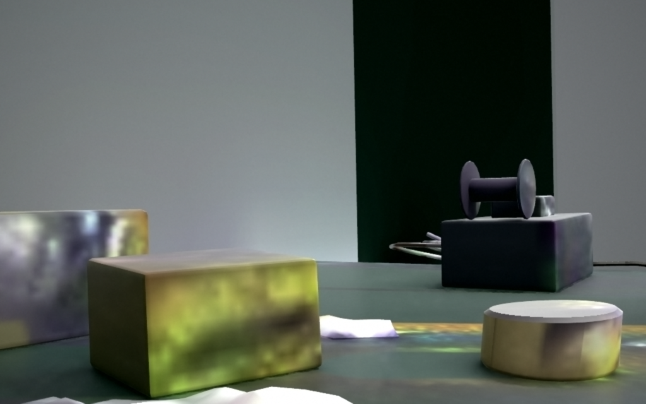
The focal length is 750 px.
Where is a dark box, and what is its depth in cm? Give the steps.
Pixel: (486, 259)
Edge pixels: (516, 177), (516, 291)
Apparent size = 291 − 177 = 114 px
Physical size ≈ 11.0 cm
Distance = focal length × physical size / apparent size = 750 × 11.0 / 114 = 72.4 cm
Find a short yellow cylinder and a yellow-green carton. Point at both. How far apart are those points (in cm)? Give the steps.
Short yellow cylinder: at (563, 343), depth ≈ 37.4 cm
Yellow-green carton: at (270, 314), depth ≈ 39.5 cm
Gap across the image ≈ 14.7 cm
Depth gap = 39.5 − 37.4 = 2.1 cm
Straight-line distance = √(gap across the image² + depth gap²) = √(14.7² + 2.1²) = 14.8 cm
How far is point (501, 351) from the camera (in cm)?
39.2
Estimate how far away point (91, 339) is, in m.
0.422
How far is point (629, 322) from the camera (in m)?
0.538
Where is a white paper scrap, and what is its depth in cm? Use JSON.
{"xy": [330, 328], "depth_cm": 50.9}
